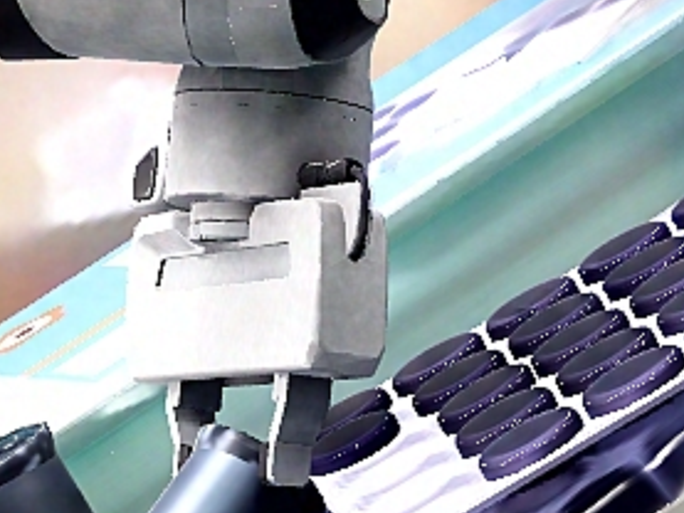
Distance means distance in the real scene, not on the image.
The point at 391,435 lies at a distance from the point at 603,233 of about 0.4 m.
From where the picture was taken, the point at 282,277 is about 1.9 m away.
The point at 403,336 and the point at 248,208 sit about 0.5 m from each other.
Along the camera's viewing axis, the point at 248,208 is 1.9 m out.
